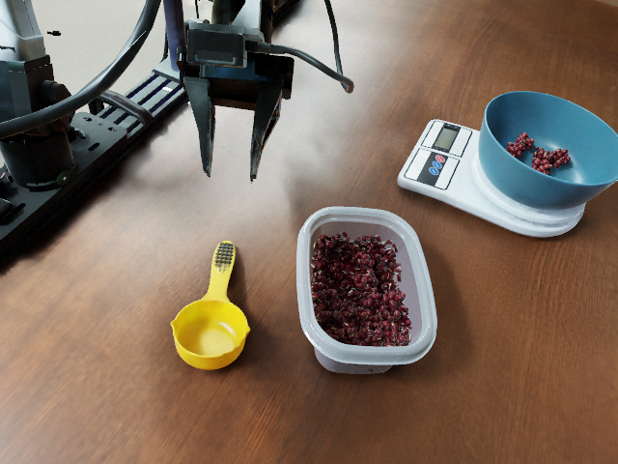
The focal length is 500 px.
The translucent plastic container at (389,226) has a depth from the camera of four hundred ninety-nine millimetres.
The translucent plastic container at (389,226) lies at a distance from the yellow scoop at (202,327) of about two hundred six millimetres.
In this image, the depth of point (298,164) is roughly six hundred thirty-eight millimetres.
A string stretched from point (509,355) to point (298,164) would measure three hundred twenty-nine millimetres.
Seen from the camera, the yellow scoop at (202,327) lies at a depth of four hundred seventy millimetres.
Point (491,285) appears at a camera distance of five hundred fifty-three millimetres.
